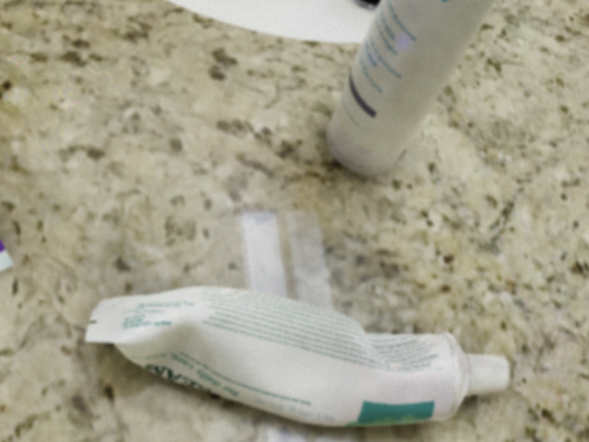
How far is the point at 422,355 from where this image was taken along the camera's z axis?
24.7cm

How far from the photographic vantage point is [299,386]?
24.0 centimetres

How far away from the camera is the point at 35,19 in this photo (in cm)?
31.4

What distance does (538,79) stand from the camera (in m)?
0.374

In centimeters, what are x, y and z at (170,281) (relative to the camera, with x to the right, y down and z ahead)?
(-5.0, 2.4, 26.8)

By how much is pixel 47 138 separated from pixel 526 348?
9.38 inches

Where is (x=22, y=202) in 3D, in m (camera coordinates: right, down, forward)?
(-0.116, -0.009, 0.268)

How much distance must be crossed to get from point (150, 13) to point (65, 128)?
8.4 centimetres

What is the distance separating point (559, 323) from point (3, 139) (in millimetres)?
273

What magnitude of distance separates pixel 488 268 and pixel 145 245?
0.517 feet

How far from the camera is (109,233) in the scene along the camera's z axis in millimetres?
271

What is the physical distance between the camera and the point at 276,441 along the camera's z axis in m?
0.248

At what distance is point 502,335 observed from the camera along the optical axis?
292 millimetres

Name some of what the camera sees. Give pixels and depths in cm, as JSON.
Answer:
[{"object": "crumpled white toothpaste tube", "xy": [228, 339], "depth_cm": 22.7}]

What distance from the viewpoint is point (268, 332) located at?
9.22 inches
